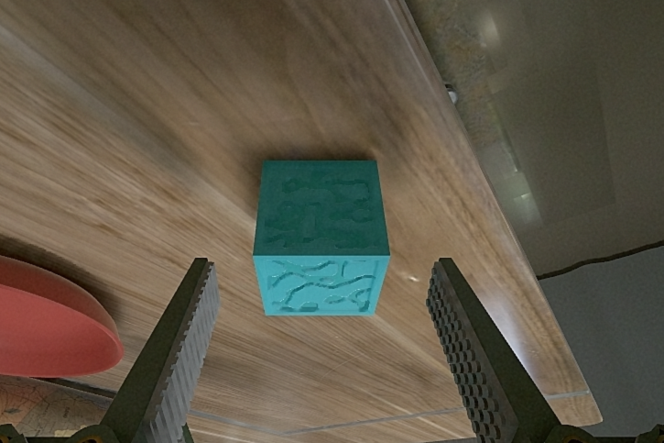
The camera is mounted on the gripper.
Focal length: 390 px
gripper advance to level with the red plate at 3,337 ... 0.090 m
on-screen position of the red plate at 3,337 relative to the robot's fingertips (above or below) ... below
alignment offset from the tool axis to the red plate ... 0.252 m left / 0.136 m down
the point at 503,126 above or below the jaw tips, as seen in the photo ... above
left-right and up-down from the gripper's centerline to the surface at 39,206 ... 0.142 m left / 0.007 m up
